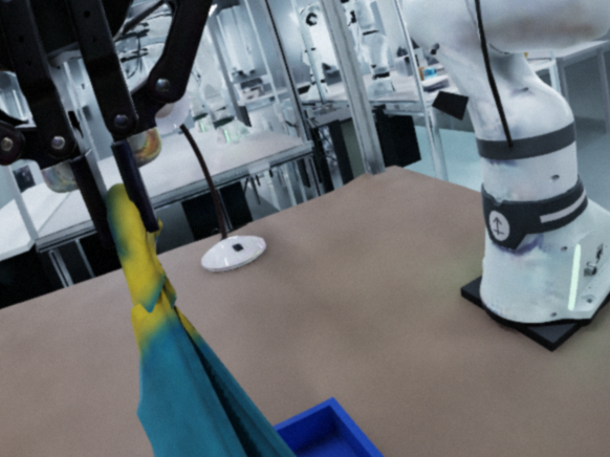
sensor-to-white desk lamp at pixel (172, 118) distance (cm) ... 75.3
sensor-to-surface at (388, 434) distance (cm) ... 38.7
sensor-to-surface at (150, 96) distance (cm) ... 14.3
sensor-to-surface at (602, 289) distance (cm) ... 42.1
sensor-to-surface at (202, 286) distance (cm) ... 78.8
